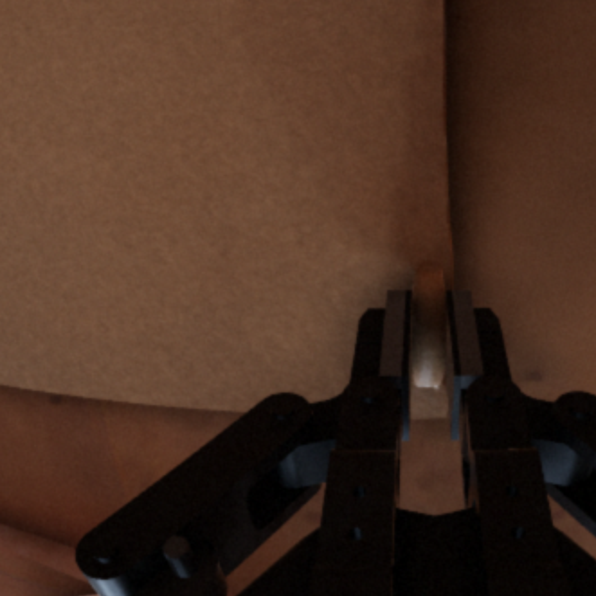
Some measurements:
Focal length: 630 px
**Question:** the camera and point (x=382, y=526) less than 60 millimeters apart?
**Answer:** Nope.

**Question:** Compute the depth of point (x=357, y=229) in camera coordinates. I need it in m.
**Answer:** 0.181 meters.

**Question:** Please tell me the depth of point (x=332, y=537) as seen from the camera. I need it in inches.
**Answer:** 3.9 inches.

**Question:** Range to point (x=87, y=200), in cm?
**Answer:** 19.3 centimeters.

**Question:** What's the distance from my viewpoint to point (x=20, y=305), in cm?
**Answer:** 20.2 centimeters.

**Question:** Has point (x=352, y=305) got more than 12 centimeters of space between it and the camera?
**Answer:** Yep.

